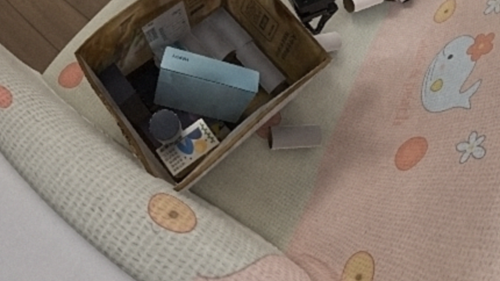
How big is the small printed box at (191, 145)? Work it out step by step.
Real span ≈ 8.3 cm
Opposite edges: (165, 164), (211, 132)
Span in pixels = √((211 − 165)² + (164 − 132)²) = 56 px
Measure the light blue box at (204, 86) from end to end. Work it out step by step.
Real span ≈ 15.0 cm
Opposite edges: (159, 74), (252, 99)
Span in pixels = √((252 − 159)² + (99 − 74)²) = 96 px
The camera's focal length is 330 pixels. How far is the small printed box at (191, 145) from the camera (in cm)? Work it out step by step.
Distance from the camera = focal length × real span / span in pixels = 330 × 8.3 / 56 = 48.9 cm
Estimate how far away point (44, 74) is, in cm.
55.6
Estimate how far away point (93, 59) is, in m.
0.422
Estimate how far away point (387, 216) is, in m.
0.440
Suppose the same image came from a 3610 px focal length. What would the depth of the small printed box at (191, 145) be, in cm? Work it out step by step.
Distance from the camera = focal length × real span / span in pixels = 3610 × 8.3 / 56 = 535.1 cm
